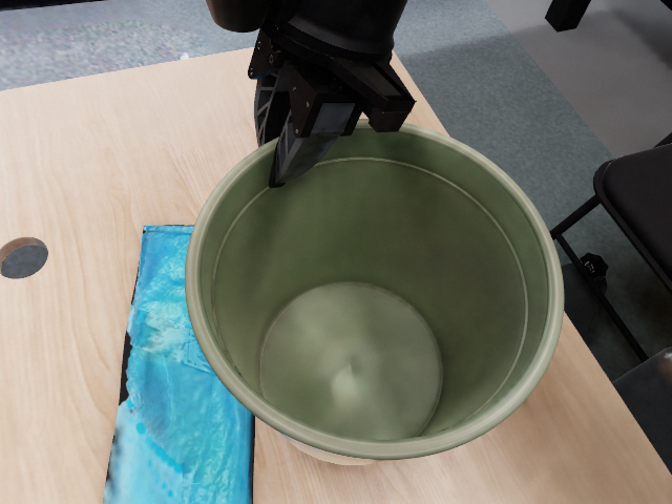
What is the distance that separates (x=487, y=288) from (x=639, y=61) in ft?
5.909

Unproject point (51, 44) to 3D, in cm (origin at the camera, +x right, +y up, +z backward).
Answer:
(-80.8, 59.0, -158.9)

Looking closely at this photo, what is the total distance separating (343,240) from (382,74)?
0.187 metres

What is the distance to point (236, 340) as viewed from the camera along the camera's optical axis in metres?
0.389

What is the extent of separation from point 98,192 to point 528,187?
3.842 ft

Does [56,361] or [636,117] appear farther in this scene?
[636,117]

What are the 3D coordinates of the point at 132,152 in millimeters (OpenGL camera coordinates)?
(-237, 116, -650)

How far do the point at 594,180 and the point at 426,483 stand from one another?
2.265 feet

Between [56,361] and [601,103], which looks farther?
[601,103]

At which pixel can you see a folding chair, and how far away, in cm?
[639, 218], 90.1 cm

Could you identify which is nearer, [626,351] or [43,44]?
[626,351]

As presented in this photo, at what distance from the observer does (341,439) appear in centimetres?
27.1

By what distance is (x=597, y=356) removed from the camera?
124.2cm

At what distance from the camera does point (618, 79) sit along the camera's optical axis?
5.796 ft

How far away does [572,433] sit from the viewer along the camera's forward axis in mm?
526

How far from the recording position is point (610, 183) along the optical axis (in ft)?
3.087

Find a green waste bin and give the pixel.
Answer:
(383, 335)

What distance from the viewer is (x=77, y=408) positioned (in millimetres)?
492

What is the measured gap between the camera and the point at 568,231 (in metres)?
1.421
